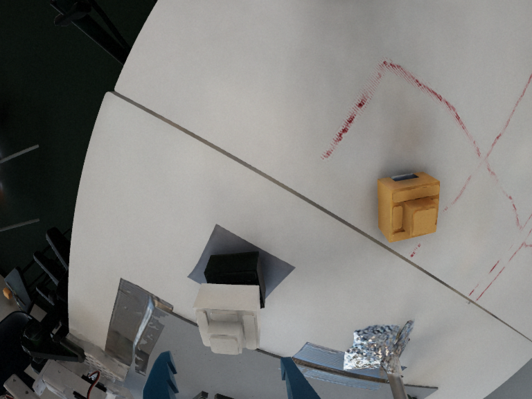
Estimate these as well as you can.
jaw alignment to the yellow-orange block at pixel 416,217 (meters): 0.084 to the right, 0.057 up
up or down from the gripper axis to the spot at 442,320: down
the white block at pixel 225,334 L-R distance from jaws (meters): 0.010 to the left
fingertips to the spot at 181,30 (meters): 0.036 to the left, 0.151 up, 0.064 forward
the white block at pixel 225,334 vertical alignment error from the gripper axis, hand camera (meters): 0.007 up
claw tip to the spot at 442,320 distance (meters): 0.200
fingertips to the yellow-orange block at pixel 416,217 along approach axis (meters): 0.030
